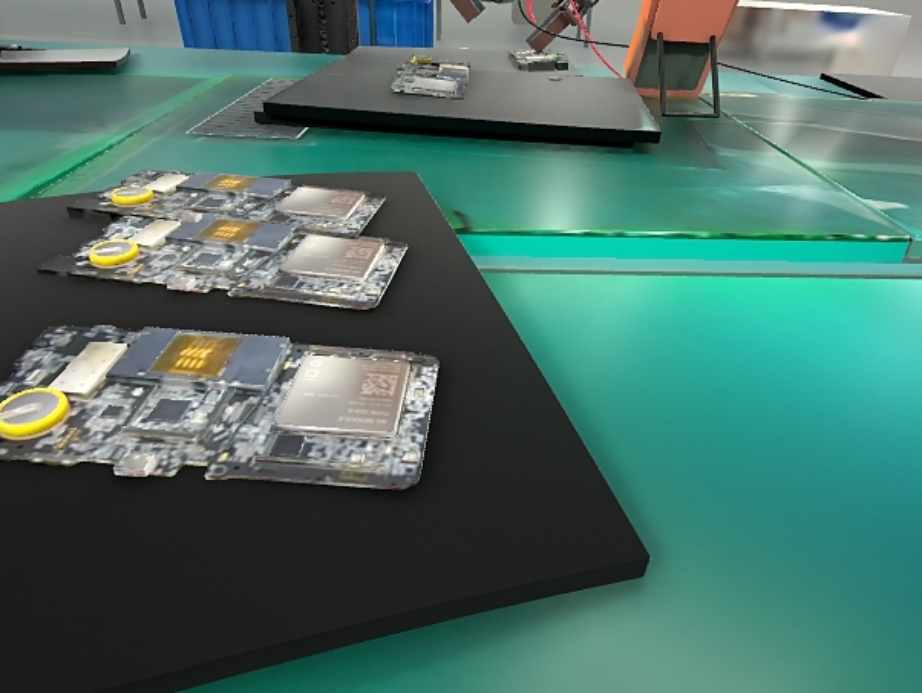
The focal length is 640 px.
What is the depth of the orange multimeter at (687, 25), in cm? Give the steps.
Actual size ~ 9.9 cm
Opposite edges: (638, 15), (724, 33)
Size in the image = sqrt((724 - 638)**2 + (33 - 15)**2) = 88 px
Distance from the camera = focal length * actual size / size in the image = 640 * 9.9 / 88 = 72.0 cm
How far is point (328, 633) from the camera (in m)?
0.17
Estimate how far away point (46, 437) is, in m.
0.21
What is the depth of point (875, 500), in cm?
24.8
